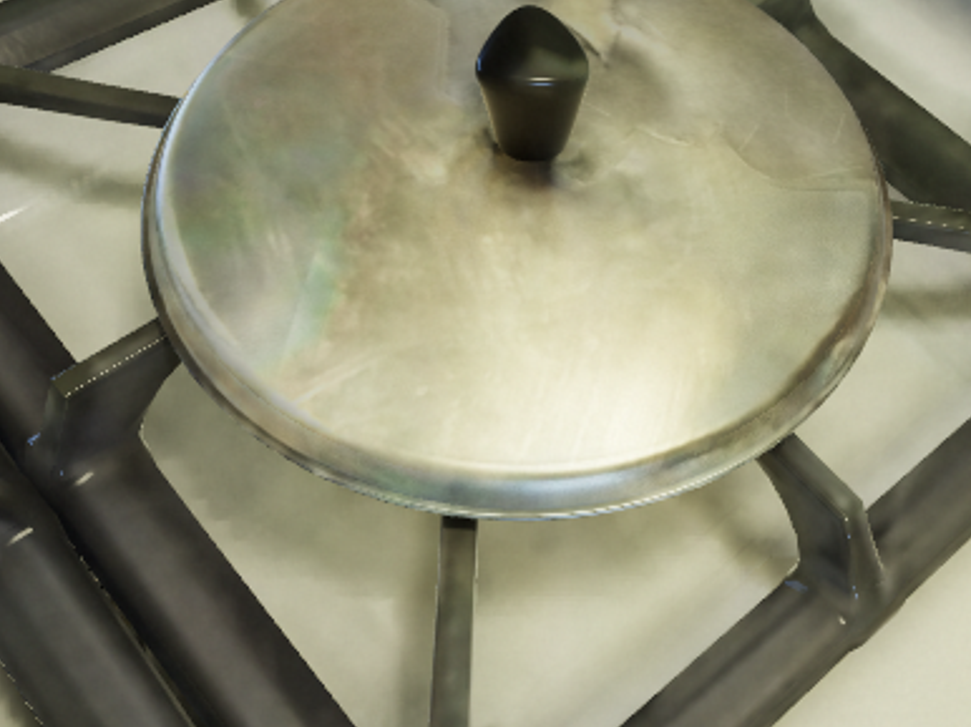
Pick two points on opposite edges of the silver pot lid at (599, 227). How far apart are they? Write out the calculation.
Physical size ≈ 15.4 cm
Edges: (140, 227), (893, 227)
Size in pixels = 893 - 140 = 753 px
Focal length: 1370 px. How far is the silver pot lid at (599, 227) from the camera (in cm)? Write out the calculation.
Depth = focal length × physical size / size in pixels = 1370 × 15.4 / 753 = 28.0 cm
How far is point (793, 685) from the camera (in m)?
0.265
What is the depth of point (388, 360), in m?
0.254
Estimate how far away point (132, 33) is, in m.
0.366
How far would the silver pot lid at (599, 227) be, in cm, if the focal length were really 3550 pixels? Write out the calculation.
Depth = focal length × physical size / size in pixels = 3550 × 15.4 / 753 = 72.6 cm
